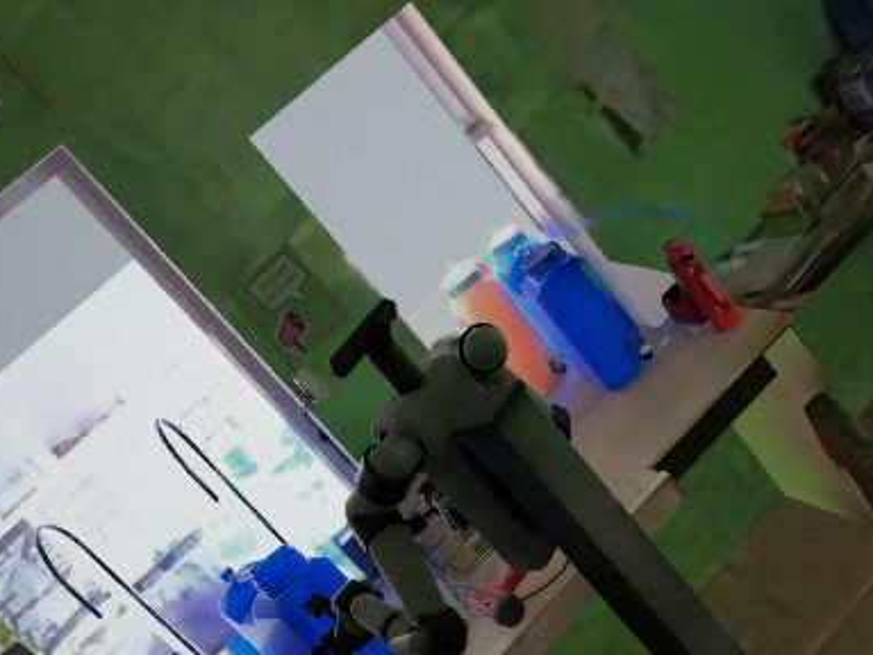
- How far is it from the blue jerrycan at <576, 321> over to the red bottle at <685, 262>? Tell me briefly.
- Roughly 0.32 m.
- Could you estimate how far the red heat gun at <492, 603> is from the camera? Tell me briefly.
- Somewhere near 2.43 m.
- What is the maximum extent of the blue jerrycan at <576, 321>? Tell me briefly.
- I'd say 0.44 m.
